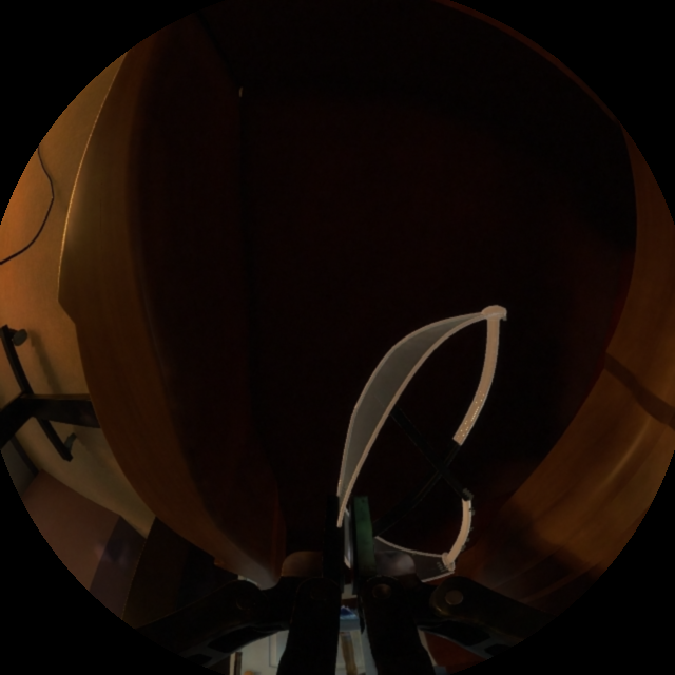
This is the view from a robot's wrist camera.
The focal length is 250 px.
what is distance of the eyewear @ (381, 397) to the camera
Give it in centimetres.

7.8 centimetres.

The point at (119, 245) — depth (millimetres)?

34 millimetres.

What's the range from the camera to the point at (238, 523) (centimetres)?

Somewhere near 9.1 centimetres.

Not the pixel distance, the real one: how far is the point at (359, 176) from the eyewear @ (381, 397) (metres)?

Somewhere around 0.101 metres.

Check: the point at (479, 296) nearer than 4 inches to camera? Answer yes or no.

No.

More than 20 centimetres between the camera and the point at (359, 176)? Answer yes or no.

No.

